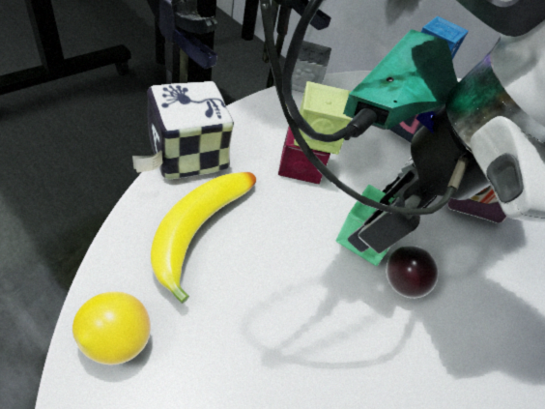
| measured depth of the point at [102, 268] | 43 cm |
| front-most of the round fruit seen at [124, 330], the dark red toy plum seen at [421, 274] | the round fruit |
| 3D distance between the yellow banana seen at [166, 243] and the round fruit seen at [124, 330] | 10 cm |
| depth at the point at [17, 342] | 107 cm |
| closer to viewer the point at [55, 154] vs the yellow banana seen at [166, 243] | the yellow banana seen at [166, 243] |
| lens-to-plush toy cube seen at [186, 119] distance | 46 cm |
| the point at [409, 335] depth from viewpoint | 44 cm |
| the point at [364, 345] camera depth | 42 cm |
